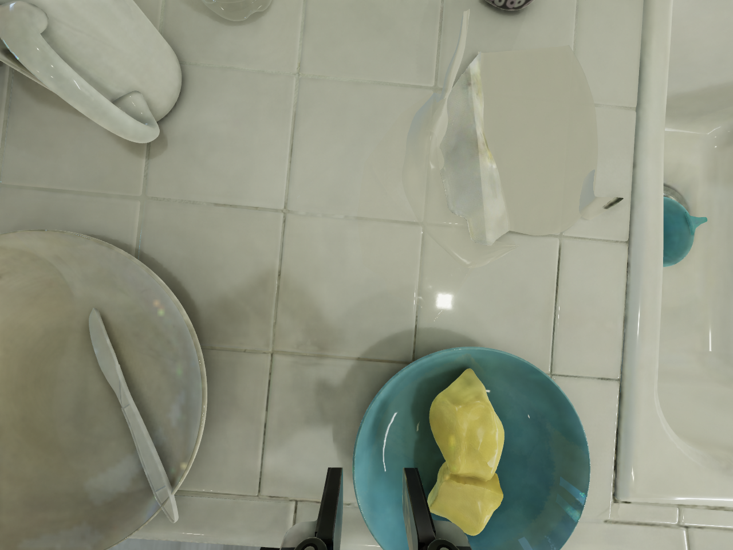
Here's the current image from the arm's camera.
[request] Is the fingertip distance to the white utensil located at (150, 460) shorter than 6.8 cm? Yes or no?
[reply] no
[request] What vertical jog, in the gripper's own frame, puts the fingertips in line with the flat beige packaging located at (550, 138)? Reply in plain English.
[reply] In the gripper's frame, the flat beige packaging sits relative to its pointing line, up or down, at 21.9 cm up.
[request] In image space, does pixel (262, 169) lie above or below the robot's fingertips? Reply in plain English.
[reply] In the picture, pixel (262, 169) is above the robot's fingertips.
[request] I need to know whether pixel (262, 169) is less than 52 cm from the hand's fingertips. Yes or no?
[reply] yes
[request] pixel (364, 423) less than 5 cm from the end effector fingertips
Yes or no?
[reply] yes
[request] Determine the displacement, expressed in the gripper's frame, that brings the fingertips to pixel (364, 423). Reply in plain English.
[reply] Using the gripper's own axes, the move from the fingertips to pixel (364, 423) is 0.5 cm left, 1.5 cm up and 3.0 cm forward.
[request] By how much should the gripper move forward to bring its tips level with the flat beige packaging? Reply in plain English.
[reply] Projected onto the approach axis, the distance from the fingertips to the flat beige packaging comes to 6.8 cm.
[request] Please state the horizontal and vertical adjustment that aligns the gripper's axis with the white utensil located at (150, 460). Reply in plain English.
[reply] The in-plane displacement from the gripper axis to the white utensil located at (150, 460) amounts to 14.6 cm left and 1.5 cm down.
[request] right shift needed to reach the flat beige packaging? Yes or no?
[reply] yes
